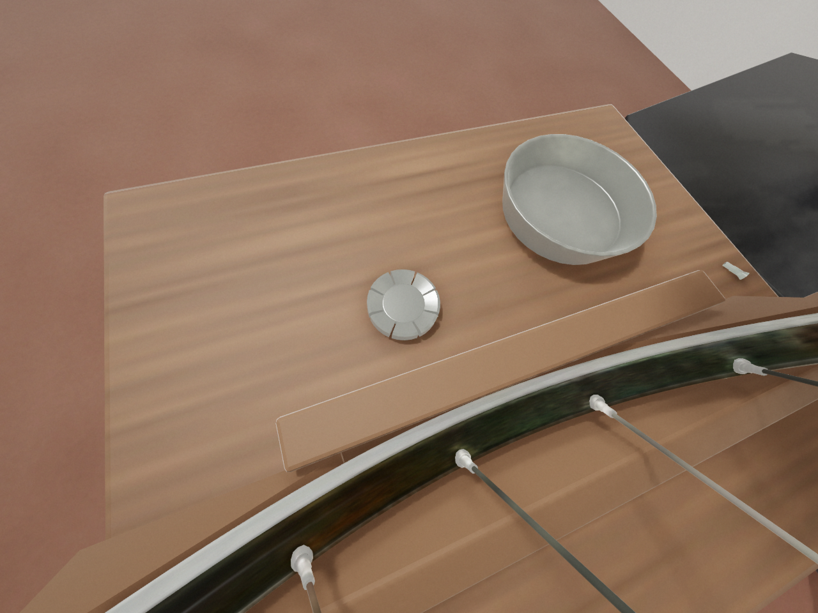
I'm curious how wide the round light grey disc located at 423,302 is. Tell me briefly.

Just about 4.0 centimeters.

From this photo, how wide is the round grey container located at 556,204? Tell me briefly.

About 10.0 centimeters across.

From where this photo was taken, how far away is the round grey container located at 556,204? Tell me briefly.

Its depth is about 21.0 centimeters.

